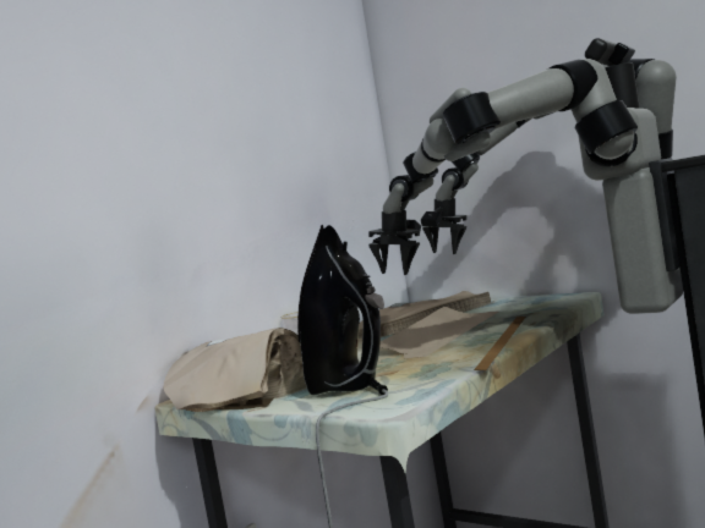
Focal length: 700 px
Compute the depth of the black iron @ <320, 309> in camera coordinates.
1: 1.3 m
2: 0.8 m
3: 0.5 m
4: 0.3 m
1

Compute the depth of pixel <190, 313> in camera coordinates.
1: 2.8 m
2: 1.6 m
3: 0.9 m
4: 5.0 m
2

Depth estimate for the brown wooden ruler @ <512, 329>, please.
1: 2.9 m
2: 0.9 m
3: 1.6 m
3

